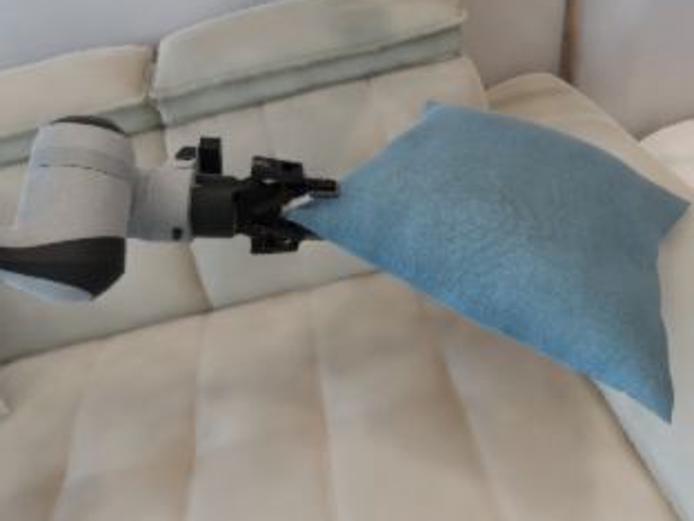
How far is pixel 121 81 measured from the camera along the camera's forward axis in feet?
3.07

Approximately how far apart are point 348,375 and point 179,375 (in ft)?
0.94

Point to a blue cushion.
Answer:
[526, 261]

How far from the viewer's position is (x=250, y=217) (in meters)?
0.63

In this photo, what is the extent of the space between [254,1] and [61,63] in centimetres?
39.4

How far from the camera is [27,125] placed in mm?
923

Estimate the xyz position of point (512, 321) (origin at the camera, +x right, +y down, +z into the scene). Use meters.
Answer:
(0.168, 0.058, 0.562)

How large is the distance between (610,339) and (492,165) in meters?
0.22

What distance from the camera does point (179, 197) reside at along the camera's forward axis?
0.58 meters

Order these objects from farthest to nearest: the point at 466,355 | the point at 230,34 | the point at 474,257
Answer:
the point at 230,34, the point at 466,355, the point at 474,257

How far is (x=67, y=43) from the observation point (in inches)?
40.87

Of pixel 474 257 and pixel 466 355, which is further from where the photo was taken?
pixel 466 355

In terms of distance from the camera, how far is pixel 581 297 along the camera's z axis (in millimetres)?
541

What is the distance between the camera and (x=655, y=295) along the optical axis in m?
0.60

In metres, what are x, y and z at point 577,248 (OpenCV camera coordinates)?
(0.238, -0.017, 0.564)

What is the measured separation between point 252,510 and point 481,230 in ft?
1.55

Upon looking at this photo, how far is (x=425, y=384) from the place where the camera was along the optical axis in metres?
0.83

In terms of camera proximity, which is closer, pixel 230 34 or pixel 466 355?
pixel 466 355
